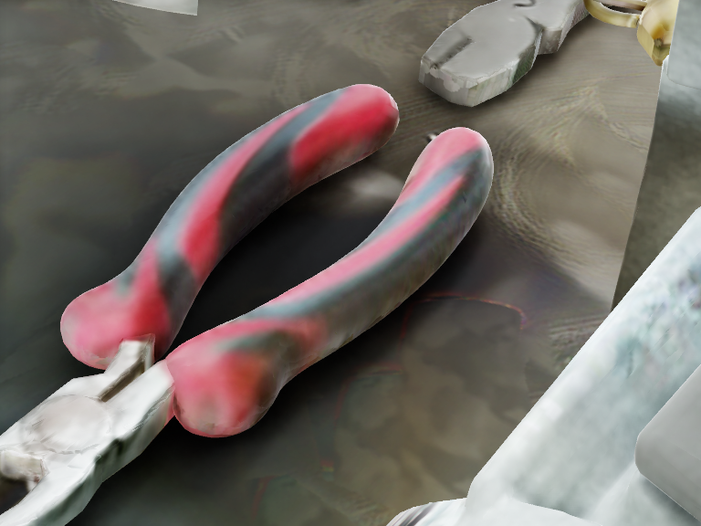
[request] Estimate how far the point at (85,159) lies from the point at (642,522) in the physical scene.
[reply] Around 26.7 centimetres
[request] I'd like to know which is nearer the camera: the pliers at pixel (495,49) or the point at (642,522).
[reply] The point at (642,522)
[request] Depth of the point at (549,364) from the viewer?
[reply] Around 38.3 centimetres
